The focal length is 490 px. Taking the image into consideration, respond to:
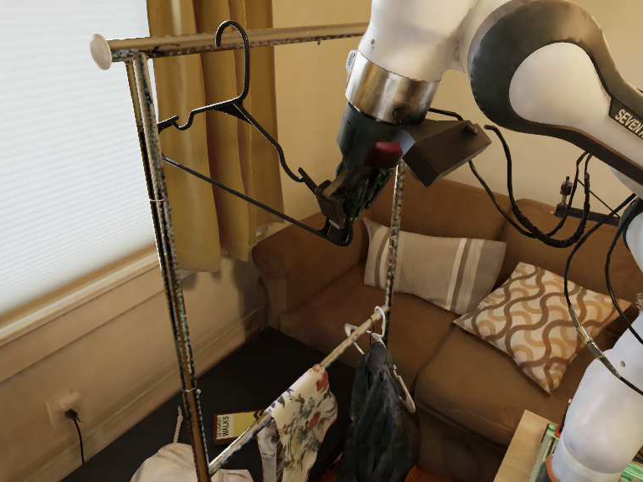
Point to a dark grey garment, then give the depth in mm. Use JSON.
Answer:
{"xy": [383, 453], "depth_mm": 1334}

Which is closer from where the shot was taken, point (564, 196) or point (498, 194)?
point (564, 196)

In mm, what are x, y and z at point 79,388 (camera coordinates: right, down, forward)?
(-872, 536, 1825)

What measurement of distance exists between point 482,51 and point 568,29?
0.06 meters

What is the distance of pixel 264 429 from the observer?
113.1 cm

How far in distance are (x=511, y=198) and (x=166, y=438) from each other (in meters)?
1.33

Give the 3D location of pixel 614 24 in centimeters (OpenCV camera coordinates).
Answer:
(121.2, -89.4, 194.3)

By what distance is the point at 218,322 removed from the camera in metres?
2.38

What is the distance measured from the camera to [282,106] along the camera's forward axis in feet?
7.61

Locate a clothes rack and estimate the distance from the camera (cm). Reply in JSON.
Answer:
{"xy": [146, 48], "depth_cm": 59.0}

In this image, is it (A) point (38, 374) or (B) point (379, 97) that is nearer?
(B) point (379, 97)

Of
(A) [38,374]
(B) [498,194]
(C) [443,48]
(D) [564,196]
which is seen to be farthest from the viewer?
(B) [498,194]

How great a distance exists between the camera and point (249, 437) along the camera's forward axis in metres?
1.03

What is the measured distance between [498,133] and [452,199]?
172.9 cm

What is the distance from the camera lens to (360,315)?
6.759 ft

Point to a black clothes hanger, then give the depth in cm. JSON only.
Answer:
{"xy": [238, 112], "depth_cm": 63.9}

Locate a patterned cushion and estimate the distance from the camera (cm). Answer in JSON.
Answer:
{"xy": [538, 330], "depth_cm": 177.6}

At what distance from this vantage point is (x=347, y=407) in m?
1.62

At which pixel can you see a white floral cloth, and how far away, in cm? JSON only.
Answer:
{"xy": [318, 409], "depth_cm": 122.7}

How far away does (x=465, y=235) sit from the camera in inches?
87.60

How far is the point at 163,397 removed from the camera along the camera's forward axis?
7.168 feet

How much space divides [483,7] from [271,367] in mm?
1567
